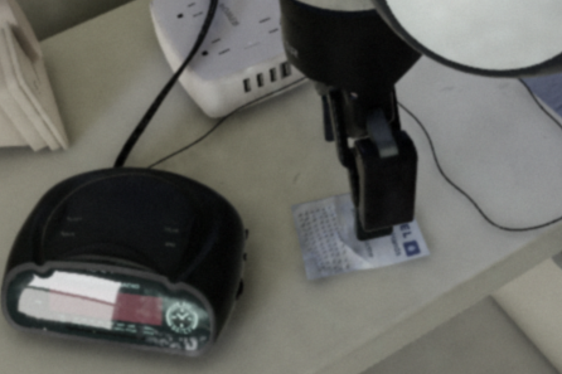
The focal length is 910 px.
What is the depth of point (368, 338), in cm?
52.5
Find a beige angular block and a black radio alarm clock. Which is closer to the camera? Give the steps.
Beige angular block: pixel (32, 115), depth ~ 60.3 cm
Black radio alarm clock: pixel (122, 262), depth ~ 50.9 cm
Compare the depths: 50.9 < 60.3
Answer: black radio alarm clock
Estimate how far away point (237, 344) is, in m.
0.529
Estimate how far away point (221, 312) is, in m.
0.508
